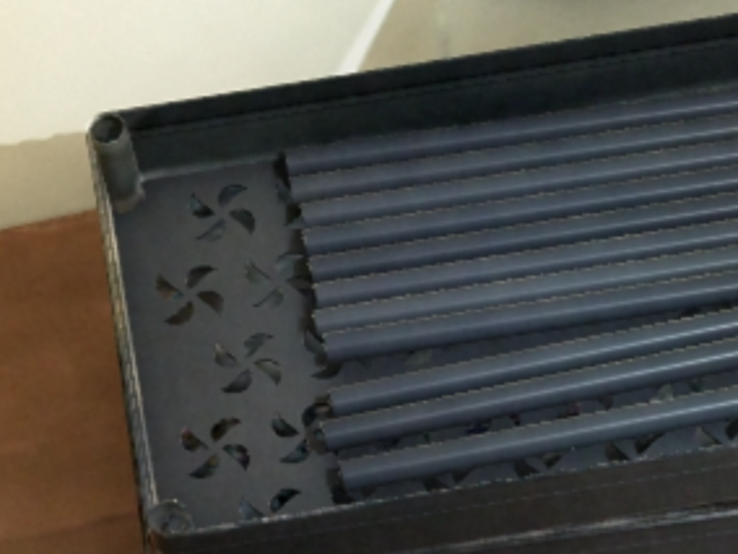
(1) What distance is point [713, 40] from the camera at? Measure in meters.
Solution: 2.30 m
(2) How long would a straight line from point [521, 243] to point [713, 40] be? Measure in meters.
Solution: 0.11 m
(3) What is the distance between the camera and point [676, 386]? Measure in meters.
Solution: 2.25 m
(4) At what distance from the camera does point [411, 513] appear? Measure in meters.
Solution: 2.19 m
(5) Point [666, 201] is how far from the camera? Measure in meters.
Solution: 2.29 m
